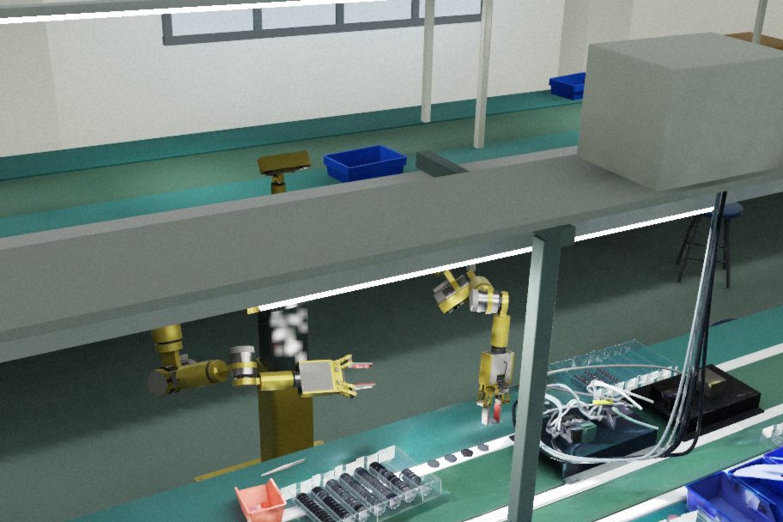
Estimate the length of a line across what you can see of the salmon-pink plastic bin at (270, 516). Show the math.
True size ≈ 11.7 cm
Edge pixels: (242, 510), (283, 497)
Size in pixels = √((283 − 242)² + (510 − 497)²) = 43 px
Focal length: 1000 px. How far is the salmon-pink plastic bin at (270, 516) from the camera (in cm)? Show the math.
Depth = focal length × true size ÷ size in pixels = 1000 × 11.7 ÷ 43 = 272.1 cm
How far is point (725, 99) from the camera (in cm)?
221.1
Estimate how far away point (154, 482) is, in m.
3.974
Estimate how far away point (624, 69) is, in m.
2.215
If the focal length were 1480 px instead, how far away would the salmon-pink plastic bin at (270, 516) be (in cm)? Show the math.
Depth = focal length × true size ÷ size in pixels = 1480 × 11.7 ÷ 43 = 402.7 cm
